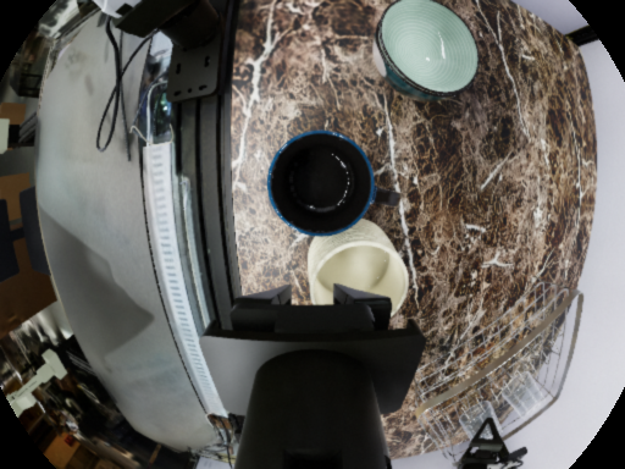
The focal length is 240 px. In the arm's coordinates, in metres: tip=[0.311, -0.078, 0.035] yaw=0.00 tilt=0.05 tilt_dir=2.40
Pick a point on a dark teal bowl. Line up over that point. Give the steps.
Dark teal bowl: pixel (410, 93)
Where the gripper would land: (313, 284)
Offset right in the picture ≈ 0.097 m
Offset up in the picture ≈ 0.181 m
Picture right, in the arm's axes = (cos(yaw), sin(yaw)) = (cos(0.00), sin(0.00)) = (1.000, 0.000)
Picture up, in the arm's axes = (-sin(yaw), cos(yaw)) = (0.000, 1.000)
Move = offset right × picture right + offset up × picture up = 0.097 × (1.000, 0.000) + 0.181 × (0.000, 1.000) = (0.097, 0.181) m
New position = tip + move = (0.311, -0.078) + (0.097, 0.181) = (0.408, 0.103) m
Length of the move = √(0.097² + 0.181²) = 0.205 m
Lined up before the move (within 0.02 m)? 0.205 ≥ 0.02, so no
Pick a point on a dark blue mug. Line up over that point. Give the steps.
Dark blue mug: pixel (337, 196)
Where the gripper would land: (313, 284)
Offset right in the picture ≈ 0.025 m
Offset up in the picture ≈ 0.070 m
Picture right, in the arm's axes = (cos(yaw), sin(yaw)) = (cos(0.00), sin(0.00)) = (1.000, 0.000)
Picture up, in the arm's axes = (-sin(yaw), cos(yaw)) = (0.000, 1.000)
Move = offset right × picture right + offset up × picture up = 0.025 × (1.000, 0.000) + 0.070 × (0.000, 1.000) = (0.025, 0.070) m
New position = tip + move = (0.311, -0.078) + (0.025, 0.070) = (0.336, -0.008) m
Length of the move = √(0.025² + 0.070²) = 0.074 m
Lined up before the move (within 0.02 m)? 0.074 ≥ 0.02, so no
